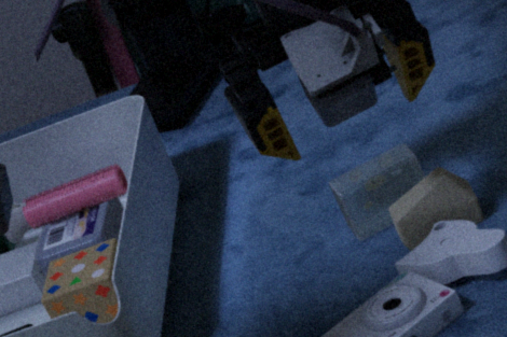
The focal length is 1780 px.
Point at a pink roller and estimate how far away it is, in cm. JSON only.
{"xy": [50, 212], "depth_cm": 145.2}
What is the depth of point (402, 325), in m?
1.173
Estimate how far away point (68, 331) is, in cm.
121.4
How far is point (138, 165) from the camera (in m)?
1.386
